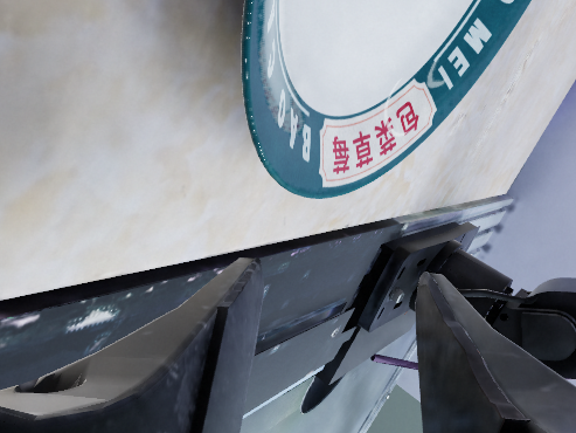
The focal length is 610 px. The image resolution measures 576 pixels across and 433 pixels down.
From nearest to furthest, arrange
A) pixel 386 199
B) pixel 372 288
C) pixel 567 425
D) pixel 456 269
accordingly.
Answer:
pixel 567 425, pixel 386 199, pixel 372 288, pixel 456 269

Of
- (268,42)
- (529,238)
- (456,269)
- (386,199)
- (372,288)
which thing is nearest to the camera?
(268,42)

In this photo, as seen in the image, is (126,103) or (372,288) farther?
(372,288)

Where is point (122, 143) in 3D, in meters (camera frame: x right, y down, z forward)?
(-0.046, -0.020, 0.175)

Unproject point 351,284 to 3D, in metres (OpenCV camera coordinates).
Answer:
(0.043, 0.047, 0.416)

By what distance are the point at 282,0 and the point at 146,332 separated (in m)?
0.102

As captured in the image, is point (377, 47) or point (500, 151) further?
point (500, 151)

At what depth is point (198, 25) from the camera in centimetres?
17.3

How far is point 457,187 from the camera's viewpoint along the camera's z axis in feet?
1.676

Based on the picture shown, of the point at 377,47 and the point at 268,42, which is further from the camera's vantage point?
the point at 377,47

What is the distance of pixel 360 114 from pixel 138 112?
9.7 centimetres

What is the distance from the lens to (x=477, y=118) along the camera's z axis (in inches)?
17.48

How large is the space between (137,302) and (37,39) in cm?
10.8

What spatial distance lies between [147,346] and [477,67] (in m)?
0.231

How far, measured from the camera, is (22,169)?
6.03 inches

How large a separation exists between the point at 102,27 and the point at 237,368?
86mm

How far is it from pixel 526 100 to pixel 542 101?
0.070 meters

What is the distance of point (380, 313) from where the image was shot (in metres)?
0.441

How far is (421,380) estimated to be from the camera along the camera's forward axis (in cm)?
13.8

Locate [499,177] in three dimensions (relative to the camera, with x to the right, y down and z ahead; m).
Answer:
(0.220, -0.041, 0.629)

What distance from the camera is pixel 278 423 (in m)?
0.481

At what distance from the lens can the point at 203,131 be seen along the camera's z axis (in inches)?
7.91

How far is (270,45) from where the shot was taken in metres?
0.155
